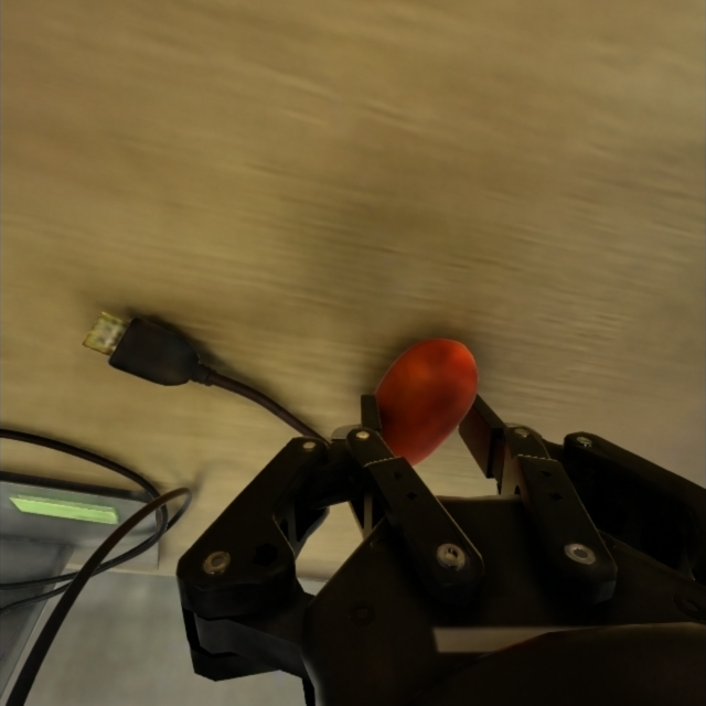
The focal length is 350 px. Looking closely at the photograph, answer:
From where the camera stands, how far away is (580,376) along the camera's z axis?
163 millimetres

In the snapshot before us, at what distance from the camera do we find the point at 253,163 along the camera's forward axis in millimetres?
100

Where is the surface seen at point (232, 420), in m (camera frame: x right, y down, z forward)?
(-0.067, 0.037, 0.196)

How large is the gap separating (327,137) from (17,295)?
133 mm

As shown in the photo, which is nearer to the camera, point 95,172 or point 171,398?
point 95,172

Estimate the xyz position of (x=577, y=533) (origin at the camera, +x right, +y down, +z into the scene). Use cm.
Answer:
(4.7, 3.8, 7.5)

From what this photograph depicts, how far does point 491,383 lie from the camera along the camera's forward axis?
0.168 metres

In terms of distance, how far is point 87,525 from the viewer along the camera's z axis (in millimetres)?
301

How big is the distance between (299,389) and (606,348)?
137 mm

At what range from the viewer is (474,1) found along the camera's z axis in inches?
3.00

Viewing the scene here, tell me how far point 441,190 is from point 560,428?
15.4cm

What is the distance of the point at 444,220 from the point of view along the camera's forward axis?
111mm

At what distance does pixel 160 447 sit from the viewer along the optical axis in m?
0.219

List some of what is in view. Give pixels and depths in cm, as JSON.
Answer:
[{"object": "dark cable", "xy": [28, 680], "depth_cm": 12.0}, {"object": "reddish-orange oval capsule", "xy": [407, 388], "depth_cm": 13.8}, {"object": "pale green sticky note", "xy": [96, 511], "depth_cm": 26.5}]

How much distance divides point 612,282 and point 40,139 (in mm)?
184

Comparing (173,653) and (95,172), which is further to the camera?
(173,653)

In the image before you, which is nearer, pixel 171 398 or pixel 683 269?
pixel 683 269

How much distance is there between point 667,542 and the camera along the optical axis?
0.102 metres
